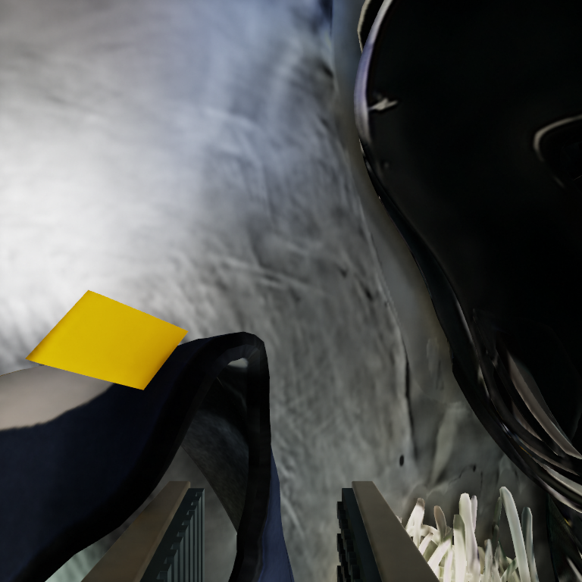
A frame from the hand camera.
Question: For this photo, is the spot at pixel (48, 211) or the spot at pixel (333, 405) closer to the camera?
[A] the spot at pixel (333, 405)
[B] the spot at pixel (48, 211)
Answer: B

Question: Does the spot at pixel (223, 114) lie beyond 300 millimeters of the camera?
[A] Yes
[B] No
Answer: B

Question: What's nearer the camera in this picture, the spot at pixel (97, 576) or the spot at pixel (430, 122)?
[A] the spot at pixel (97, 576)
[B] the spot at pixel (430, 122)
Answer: A

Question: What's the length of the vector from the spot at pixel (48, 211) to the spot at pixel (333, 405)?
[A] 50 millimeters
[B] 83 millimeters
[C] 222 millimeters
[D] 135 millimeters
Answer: D

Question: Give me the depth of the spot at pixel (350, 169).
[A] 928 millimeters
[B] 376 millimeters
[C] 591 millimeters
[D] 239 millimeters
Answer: D

